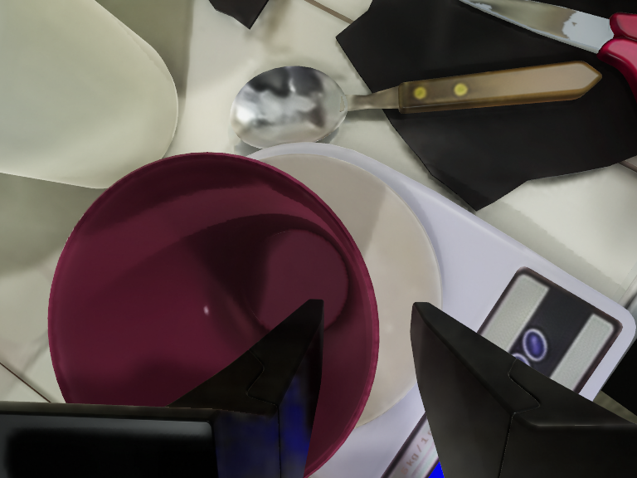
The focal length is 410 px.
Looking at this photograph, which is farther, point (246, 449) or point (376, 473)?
point (376, 473)

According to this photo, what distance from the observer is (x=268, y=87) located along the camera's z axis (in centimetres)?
23.1

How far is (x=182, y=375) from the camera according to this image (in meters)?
0.146

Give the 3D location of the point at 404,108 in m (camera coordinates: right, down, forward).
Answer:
(0.045, -0.068, 0.213)

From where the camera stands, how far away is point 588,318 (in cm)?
19.4

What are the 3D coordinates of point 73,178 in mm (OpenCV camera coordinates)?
(-127, -32, 211)

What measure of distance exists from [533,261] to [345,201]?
0.313 ft

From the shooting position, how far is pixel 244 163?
10.2 centimetres

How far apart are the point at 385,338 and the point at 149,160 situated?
0.165 meters

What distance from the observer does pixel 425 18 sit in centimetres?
22.0

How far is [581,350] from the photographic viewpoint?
0.640ft

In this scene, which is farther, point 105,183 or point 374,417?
point 105,183

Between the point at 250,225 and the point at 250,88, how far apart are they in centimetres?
9.3

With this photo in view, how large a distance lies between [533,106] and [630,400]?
1.064 ft

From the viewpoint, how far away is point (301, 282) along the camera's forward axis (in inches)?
8.02

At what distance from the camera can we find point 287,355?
74mm

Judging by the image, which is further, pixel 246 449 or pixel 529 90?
pixel 529 90
